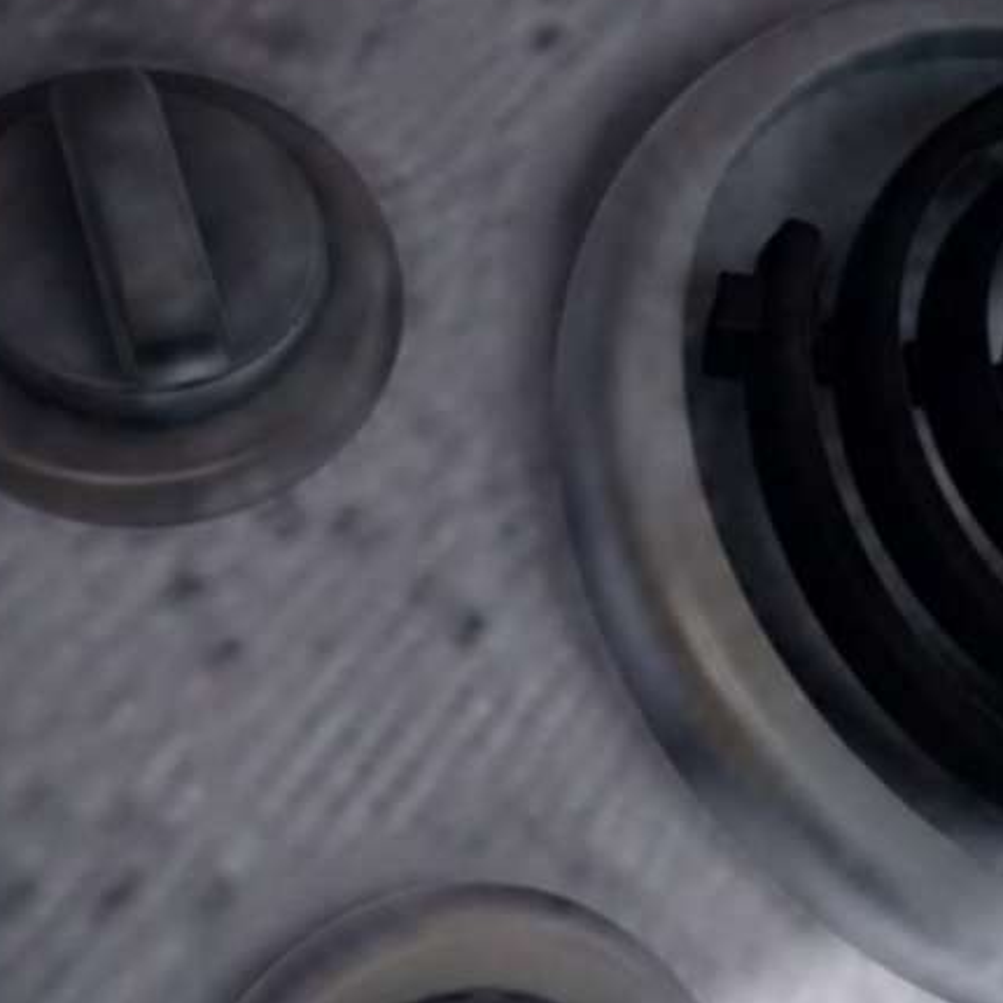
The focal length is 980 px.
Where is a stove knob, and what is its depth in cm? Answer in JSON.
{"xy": [176, 232], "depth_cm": 8.7}
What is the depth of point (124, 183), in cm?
8.7
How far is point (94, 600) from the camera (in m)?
0.096
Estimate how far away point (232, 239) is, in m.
0.098
